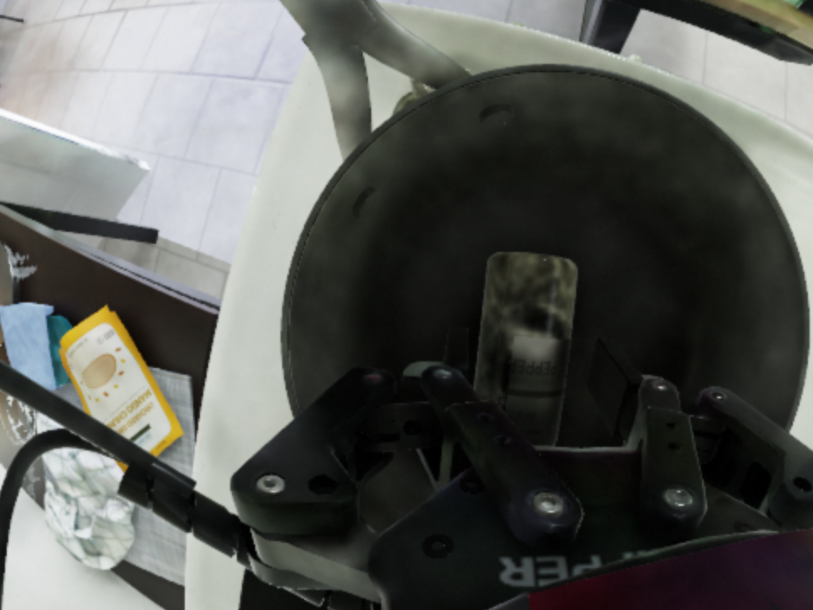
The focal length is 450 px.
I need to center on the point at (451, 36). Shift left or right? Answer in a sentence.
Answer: In the photo, the point at (451, 36) is found to the left of the gripper.
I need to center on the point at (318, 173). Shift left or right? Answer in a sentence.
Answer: In the photo, the point at (318, 173) is found to the left of the gripper.
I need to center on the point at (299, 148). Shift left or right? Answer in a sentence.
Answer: In the photo, the point at (299, 148) is found to the left of the gripper.
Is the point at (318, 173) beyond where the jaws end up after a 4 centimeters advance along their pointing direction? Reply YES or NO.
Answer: YES.
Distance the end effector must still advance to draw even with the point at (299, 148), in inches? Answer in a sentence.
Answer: For the fingertips to be even with the point at (299, 148), the arm must advance 3.7 inches.
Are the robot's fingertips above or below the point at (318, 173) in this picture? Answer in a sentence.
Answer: The robot's fingertips appear below the point at (318, 173) in the picture.
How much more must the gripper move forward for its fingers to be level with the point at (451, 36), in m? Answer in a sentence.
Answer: In the pointing direction, the distance still to close between the jaws and the point at (451, 36) is 0.109 meters.
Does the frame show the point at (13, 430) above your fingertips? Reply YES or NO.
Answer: NO.
